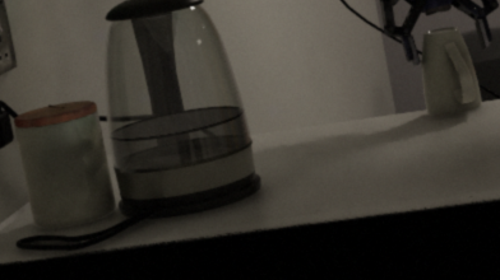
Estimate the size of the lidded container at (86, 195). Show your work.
True span ~ 11.8 cm
Opposite edges: (57, 123), (77, 225)
Span in pixels = sqrt((77 - 57)**2 + (225 - 123)**2) = 104 px
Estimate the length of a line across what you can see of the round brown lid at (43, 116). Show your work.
True span ~ 9.6 cm
Opposite edges: (14, 122), (96, 106)
Span in pixels = sqrt((96 - 14)**2 + (122 - 106)**2) = 84 px
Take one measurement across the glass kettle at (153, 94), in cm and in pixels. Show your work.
True span ~ 14.8 cm
Opposite edges: (106, 106), (234, 76)
Span in pixels = sqrt((234 - 106)**2 + (106 - 76)**2) = 131 px
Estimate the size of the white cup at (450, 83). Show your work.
True span ~ 11.3 cm
Opposite edges: (441, 28), (455, 113)
Span in pixels = sqrt((455 - 441)**2 + (113 - 28)**2) = 86 px
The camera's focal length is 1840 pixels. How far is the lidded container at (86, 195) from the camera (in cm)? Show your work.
Distance = focal length * true span / span in pixels = 1840 * 11.8 / 104 = 208.8 cm
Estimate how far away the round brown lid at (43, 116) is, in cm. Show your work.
Distance = focal length * true span / span in pixels = 1840 * 9.6 / 84 = 210.3 cm
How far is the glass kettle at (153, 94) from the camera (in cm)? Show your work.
Distance = focal length * true span / span in pixels = 1840 * 14.8 / 131 = 207.9 cm
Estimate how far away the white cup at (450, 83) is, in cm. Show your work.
Distance = focal length * true span / span in pixels = 1840 * 11.3 / 86 = 241.8 cm
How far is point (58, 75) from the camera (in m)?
2.437
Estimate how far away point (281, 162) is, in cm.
222.8
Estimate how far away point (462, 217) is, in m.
1.817
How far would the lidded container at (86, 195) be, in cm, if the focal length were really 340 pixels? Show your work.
Distance = focal length * true span / span in pixels = 340 * 11.8 / 104 = 38.6 cm
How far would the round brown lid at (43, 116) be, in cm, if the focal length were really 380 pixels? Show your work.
Distance = focal length * true span / span in pixels = 380 * 9.6 / 84 = 43.4 cm
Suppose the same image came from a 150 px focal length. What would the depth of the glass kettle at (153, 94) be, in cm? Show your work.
Distance = focal length * true span / span in pixels = 150 * 14.8 / 131 = 16.9 cm
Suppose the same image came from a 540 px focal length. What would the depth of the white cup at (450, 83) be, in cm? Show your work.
Distance = focal length * true span / span in pixels = 540 * 11.3 / 86 = 71.0 cm
